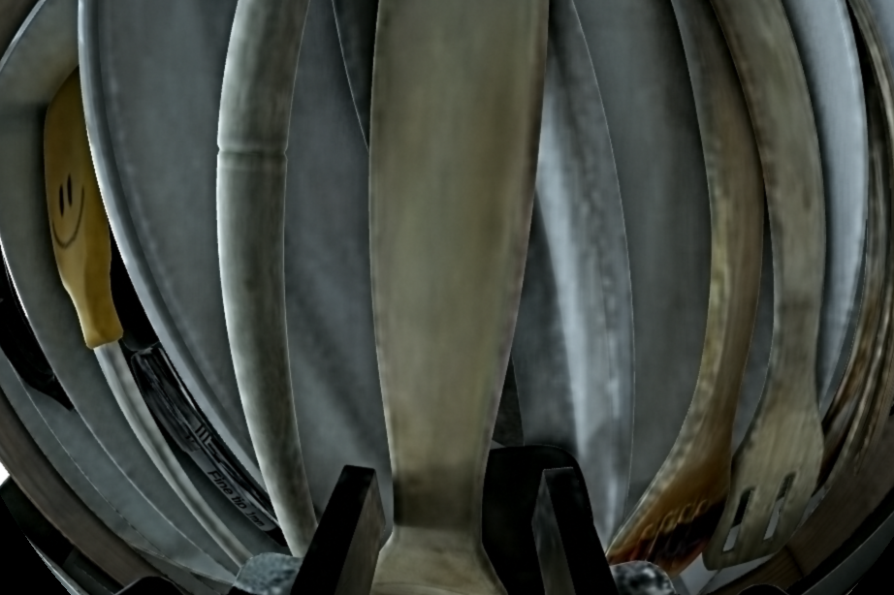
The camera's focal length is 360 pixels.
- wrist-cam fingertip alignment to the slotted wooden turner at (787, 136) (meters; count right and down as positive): (+0.090, -0.089)
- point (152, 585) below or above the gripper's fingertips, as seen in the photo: below
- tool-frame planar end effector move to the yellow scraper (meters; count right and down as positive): (-0.129, -0.063)
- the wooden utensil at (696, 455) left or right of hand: right
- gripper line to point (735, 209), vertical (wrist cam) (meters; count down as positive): -0.068
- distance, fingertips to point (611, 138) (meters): 0.103
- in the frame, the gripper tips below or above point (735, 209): below
